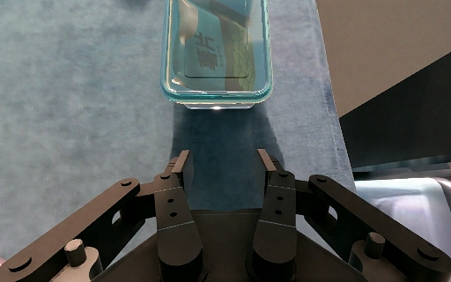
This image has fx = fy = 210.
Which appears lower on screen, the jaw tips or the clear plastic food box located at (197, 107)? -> The jaw tips
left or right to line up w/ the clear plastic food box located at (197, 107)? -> Left
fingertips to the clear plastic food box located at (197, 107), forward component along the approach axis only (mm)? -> 104 mm
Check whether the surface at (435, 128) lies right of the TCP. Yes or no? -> Yes
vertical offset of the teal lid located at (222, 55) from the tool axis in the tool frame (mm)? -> Up: 78 mm
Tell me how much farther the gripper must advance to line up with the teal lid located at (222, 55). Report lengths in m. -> 0.088 m
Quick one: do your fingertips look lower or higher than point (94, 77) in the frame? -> Lower
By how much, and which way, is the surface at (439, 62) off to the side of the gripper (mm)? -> Right: 323 mm
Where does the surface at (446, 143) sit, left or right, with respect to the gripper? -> Right
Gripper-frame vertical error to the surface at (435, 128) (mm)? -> Down: 21 mm
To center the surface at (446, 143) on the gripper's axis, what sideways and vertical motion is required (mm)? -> Right: 325 mm, down: 37 mm
